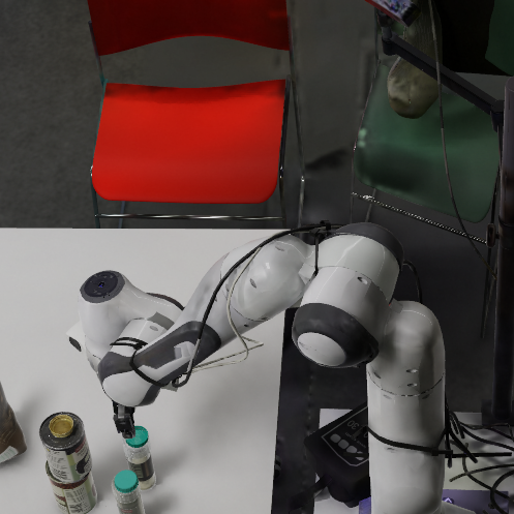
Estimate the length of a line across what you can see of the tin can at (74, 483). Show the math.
Actual size ≈ 7.2 cm
Opposite edges: (52, 491), (92, 478)
Apparent size = √((92 - 52)² + (491 - 478)²) = 42 px
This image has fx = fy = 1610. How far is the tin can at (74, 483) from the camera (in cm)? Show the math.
Distance = focal length × actual size / apparent size = 1610 × 7.2 / 42 = 276.0 cm
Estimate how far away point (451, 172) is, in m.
3.610
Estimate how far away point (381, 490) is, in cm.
233.3
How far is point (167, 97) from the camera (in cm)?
389.2
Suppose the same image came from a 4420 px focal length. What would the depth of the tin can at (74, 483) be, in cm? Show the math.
Distance = focal length × actual size / apparent size = 4420 × 7.2 / 42 = 757.7 cm
